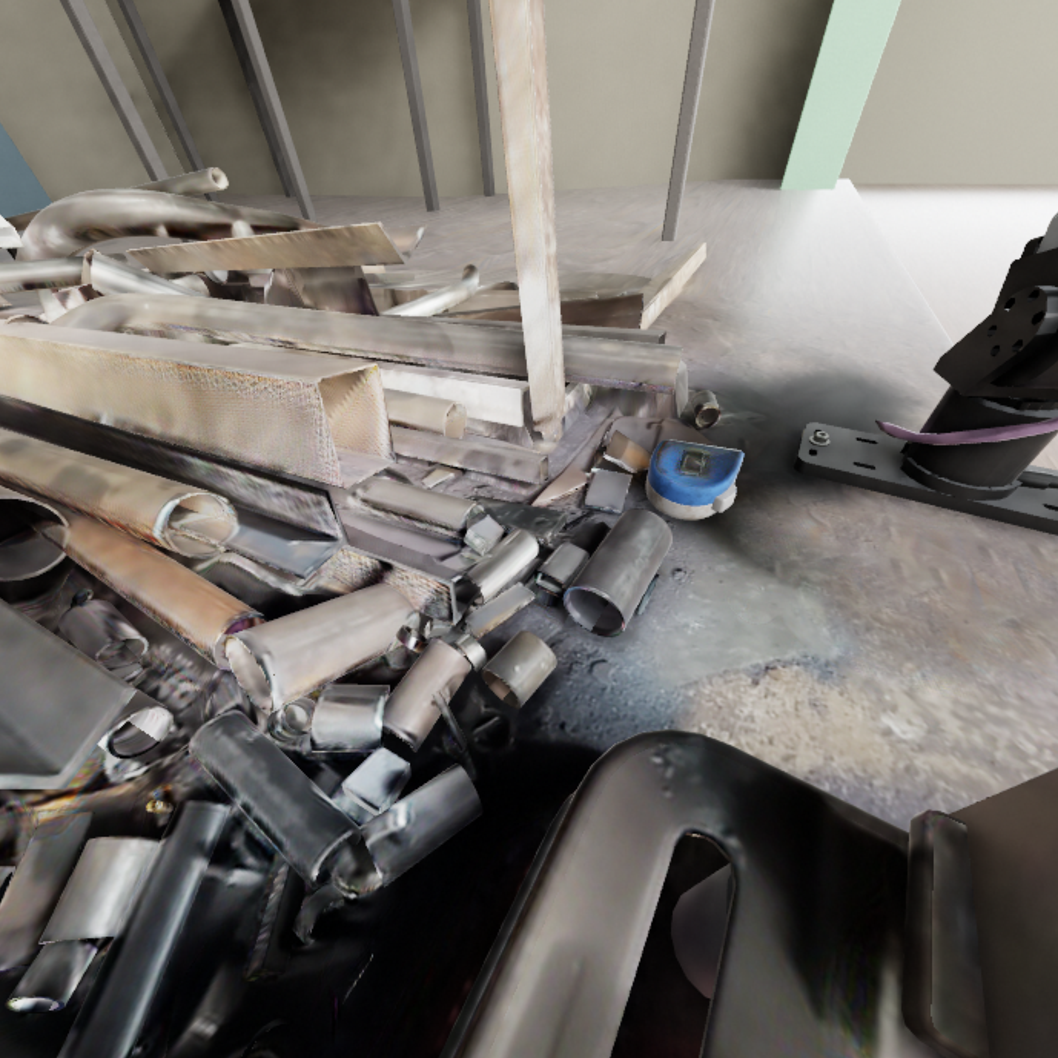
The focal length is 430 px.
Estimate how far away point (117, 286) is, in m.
0.48
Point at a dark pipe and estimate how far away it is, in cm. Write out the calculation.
Position in the image: (115, 1026)
Opposite edges: (101, 964), (156, 991)
Size in pixels = sqrt((156 - 101)^2 + (991 - 964)^2) = 61 px
Actual size ≈ 1.8 cm
Depth = focal length * actual size / size in pixels = 430 * 1.8 / 61 = 12.7 cm
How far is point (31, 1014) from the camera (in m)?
0.14
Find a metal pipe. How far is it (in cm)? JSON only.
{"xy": [183, 315], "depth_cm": 44.0}
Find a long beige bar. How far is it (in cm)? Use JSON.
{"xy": [519, 125], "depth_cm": 22.9}
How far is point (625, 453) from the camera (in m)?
0.32
